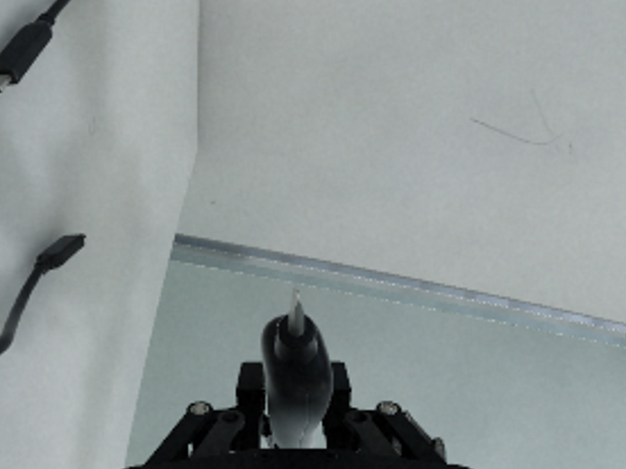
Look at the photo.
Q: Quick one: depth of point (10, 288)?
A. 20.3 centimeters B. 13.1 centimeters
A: A. 20.3 centimeters
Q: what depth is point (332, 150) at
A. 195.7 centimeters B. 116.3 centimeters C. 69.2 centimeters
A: C. 69.2 centimeters
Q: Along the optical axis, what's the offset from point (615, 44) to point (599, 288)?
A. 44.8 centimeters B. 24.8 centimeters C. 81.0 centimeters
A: A. 44.8 centimeters
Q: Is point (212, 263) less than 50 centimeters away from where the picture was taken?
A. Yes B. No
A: B. No
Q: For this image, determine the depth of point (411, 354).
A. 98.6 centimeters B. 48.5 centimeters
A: A. 98.6 centimeters
